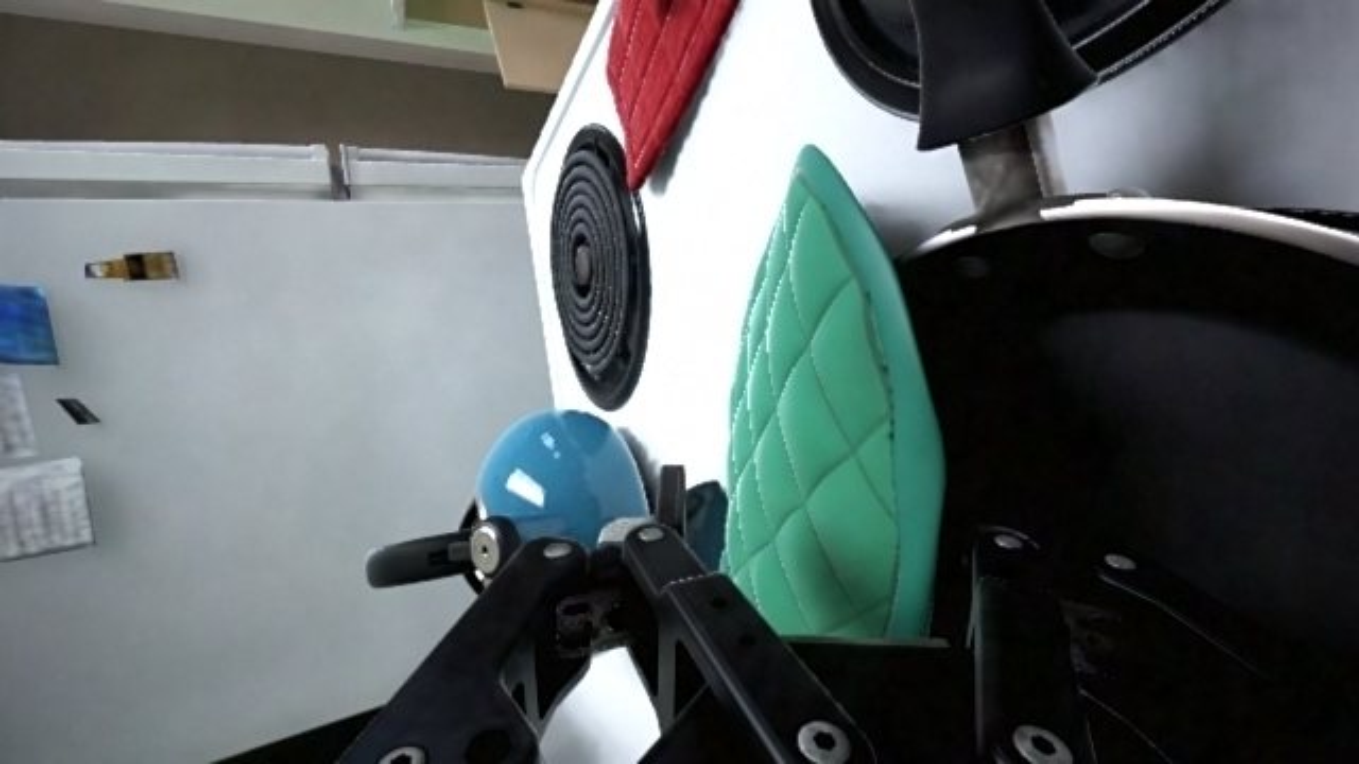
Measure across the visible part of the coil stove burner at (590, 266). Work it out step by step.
Real size ≈ 18.7 cm
Edges: (590, 152), (590, 375)
Size in pixels = 375 - 152 = 223 px
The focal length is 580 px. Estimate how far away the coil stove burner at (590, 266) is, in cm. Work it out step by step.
Depth = focal length · real size / size in pixels = 580 · 18.7 / 223 = 48.6 cm
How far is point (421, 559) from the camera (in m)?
0.37
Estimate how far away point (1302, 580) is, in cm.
12.0
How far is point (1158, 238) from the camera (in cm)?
11.6
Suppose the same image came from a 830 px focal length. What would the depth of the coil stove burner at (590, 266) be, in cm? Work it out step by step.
Depth = focal length · real size / size in pixels = 830 · 18.7 / 223 = 69.6 cm
